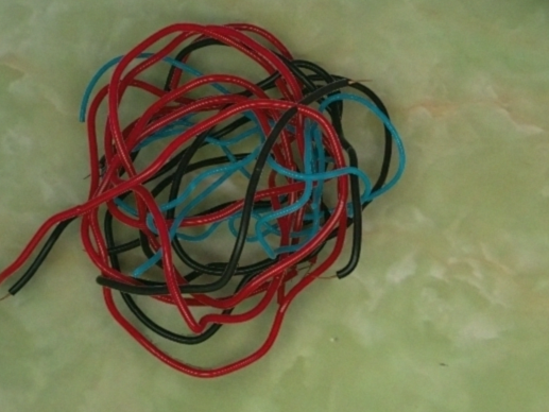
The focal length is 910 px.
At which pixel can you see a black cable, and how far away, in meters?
(228,267), 0.304 meters

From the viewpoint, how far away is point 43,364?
34.8 centimetres

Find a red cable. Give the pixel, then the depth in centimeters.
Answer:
(196, 326), 30.7 centimeters

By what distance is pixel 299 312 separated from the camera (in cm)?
35.7

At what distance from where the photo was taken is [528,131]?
1.268ft

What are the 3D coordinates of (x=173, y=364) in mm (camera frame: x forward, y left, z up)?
(346, 38, -59)

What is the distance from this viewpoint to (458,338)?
0.36 meters

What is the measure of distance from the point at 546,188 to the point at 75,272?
0.20 metres

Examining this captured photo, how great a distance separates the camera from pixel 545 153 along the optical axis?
38.3 centimetres

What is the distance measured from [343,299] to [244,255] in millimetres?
43

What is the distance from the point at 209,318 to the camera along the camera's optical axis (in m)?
0.31

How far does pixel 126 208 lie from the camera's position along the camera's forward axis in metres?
0.34

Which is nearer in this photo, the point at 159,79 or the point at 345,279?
the point at 345,279

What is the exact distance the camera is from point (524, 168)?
38.1 centimetres

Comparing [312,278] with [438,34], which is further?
[438,34]

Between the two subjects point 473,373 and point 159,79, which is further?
point 159,79

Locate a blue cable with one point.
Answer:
(305, 198)

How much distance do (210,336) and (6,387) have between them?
77mm

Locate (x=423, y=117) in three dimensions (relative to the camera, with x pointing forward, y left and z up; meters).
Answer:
(0.387, -0.064, 0.038)

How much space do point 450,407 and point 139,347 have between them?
120 millimetres
